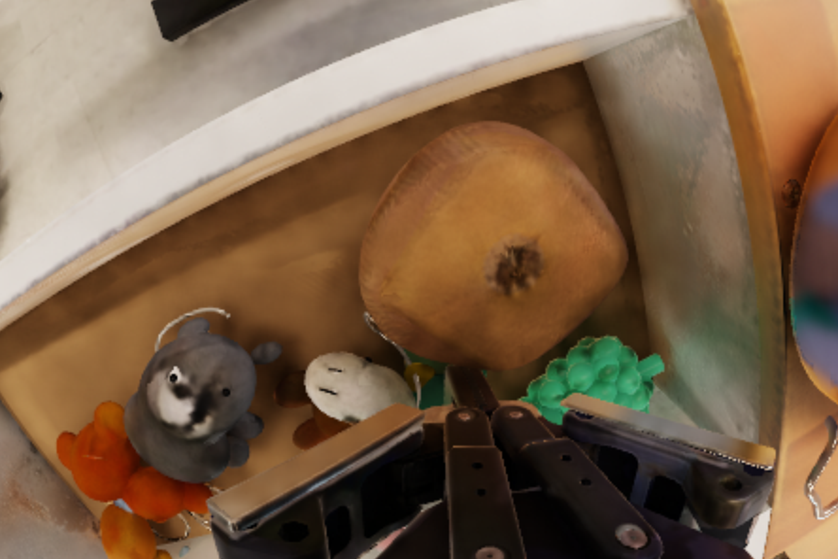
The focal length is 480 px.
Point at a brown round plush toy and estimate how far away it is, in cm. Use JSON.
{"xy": [457, 214], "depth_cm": 11.5}
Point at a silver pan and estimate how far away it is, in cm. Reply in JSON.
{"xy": [818, 267], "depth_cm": 7.4}
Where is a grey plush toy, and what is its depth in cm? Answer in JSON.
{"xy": [195, 389], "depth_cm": 14.8}
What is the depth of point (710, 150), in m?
0.10
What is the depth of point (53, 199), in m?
0.63
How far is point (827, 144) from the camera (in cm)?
7.2
